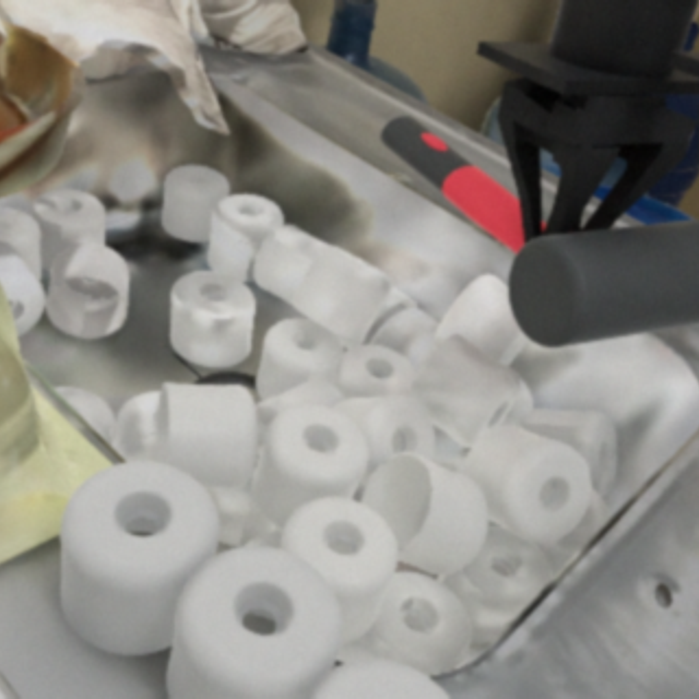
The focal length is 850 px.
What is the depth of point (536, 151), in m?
0.420
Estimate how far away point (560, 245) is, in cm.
37.8
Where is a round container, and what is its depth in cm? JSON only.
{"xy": [16, 97], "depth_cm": 62.3}
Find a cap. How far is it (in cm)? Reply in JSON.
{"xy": [271, 590], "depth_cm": 29.4}
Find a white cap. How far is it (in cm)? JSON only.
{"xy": [525, 483], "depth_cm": 45.3}
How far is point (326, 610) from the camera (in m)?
0.288
